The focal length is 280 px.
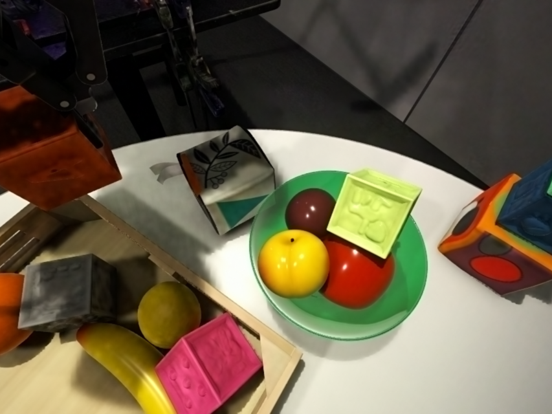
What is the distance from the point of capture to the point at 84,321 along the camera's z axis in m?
0.271

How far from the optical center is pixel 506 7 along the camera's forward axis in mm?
884

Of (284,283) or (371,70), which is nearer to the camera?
(284,283)

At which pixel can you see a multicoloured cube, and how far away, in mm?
[490,262], 288 mm

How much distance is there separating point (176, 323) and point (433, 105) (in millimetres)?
1375

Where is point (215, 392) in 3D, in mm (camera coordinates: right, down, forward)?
(-43, 131, 198)

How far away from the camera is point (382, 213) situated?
224mm

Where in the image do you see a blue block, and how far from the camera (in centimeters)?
(541, 229), 24.1 centimeters

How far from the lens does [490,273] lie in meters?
0.300

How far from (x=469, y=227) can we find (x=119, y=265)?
372mm

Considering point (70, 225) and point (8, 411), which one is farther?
point (70, 225)

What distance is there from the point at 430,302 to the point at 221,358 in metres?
0.228

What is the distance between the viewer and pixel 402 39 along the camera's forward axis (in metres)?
1.182

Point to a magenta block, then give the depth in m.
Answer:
(191, 370), 0.213 m

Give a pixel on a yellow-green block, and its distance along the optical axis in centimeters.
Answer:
[378, 212], 22.5 centimeters

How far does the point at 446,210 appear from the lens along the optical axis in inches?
14.20

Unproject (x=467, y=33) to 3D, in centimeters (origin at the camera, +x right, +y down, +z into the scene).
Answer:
(67.1, -60.7, 99.9)

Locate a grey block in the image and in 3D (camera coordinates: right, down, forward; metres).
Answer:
(83, 277), at (-0.172, 0.063, 0.249)

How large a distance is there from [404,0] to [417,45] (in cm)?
17.1

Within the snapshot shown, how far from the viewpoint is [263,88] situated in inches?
58.74

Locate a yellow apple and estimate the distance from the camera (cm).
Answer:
[294, 257], 22.1 cm

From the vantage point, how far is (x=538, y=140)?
1.018 m

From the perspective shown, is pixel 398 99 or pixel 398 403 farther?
pixel 398 99
